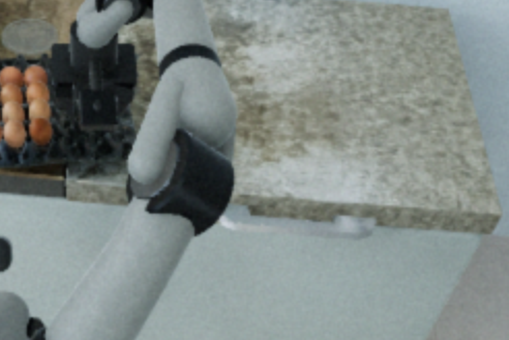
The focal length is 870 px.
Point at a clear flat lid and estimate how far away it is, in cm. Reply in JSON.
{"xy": [30, 32], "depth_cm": 175.0}
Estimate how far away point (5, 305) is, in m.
0.95
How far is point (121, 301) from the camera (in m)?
0.79
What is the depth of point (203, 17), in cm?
90.2
